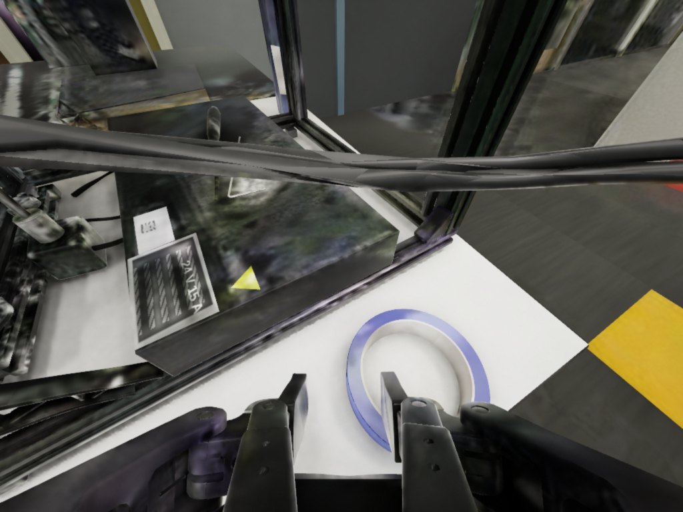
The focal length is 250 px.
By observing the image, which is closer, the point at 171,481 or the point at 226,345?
the point at 171,481

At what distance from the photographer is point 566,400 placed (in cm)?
96.6

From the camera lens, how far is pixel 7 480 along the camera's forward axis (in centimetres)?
14.6

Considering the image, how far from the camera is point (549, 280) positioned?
4.394 feet

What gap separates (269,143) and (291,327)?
0.222 meters

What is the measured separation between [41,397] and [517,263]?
1.723m

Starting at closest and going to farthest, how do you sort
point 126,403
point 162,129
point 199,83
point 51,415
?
1. point 51,415
2. point 126,403
3. point 162,129
4. point 199,83

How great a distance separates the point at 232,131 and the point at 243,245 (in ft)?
0.705

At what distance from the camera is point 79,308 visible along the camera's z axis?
0.794 feet

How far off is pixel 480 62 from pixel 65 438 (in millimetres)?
360

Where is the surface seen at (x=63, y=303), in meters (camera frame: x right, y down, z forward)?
(-0.272, 0.047, 0.245)

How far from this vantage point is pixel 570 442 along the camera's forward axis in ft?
0.206

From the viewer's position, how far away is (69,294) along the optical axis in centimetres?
25.2

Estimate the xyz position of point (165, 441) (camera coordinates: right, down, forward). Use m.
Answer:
(-0.046, 0.048, 0.065)

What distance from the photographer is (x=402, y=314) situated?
0.692 feet

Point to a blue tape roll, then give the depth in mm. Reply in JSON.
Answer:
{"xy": [473, 370], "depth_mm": 181}

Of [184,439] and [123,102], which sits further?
[123,102]

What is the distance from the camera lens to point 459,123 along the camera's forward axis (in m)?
0.208
